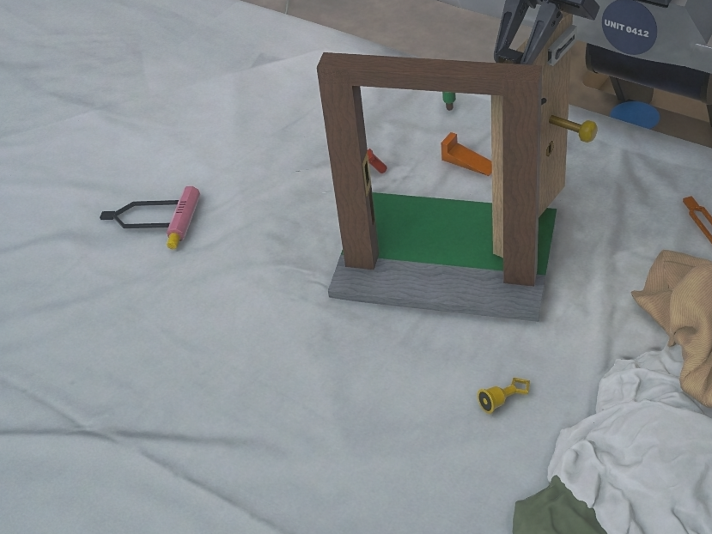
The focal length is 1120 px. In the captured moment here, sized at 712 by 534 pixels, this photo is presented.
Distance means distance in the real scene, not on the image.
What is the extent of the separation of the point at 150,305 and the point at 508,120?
0.493 meters

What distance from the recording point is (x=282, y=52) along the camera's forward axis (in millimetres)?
1715

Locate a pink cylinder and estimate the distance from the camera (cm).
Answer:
[178,219], 143.1 cm

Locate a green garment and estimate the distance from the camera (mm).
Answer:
[550, 527], 1045 mm

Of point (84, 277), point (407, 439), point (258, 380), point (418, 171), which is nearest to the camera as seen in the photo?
point (407, 439)

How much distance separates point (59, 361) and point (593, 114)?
78.4 cm

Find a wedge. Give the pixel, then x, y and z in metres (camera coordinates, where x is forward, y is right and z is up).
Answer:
(457, 156), at (1.482, 0.135, 0.146)

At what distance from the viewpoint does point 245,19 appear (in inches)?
70.57

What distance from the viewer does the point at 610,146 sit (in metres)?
1.494

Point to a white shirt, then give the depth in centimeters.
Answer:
(690, 463), 106.9 centimeters

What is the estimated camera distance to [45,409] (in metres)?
1.247

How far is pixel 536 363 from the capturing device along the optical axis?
4.066 ft

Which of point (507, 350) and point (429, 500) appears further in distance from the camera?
point (507, 350)

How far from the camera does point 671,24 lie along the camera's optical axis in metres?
1.441

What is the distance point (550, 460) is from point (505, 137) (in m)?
0.335

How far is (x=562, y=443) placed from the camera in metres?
1.145

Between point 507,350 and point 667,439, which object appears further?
point 507,350

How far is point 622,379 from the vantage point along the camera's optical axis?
3.844 ft

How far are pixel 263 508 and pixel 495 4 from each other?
820 mm

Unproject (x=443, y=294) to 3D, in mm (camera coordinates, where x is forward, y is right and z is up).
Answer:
(1306, 102, -32)

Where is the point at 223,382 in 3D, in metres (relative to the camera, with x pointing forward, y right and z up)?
(1.255, -0.148, -0.129)
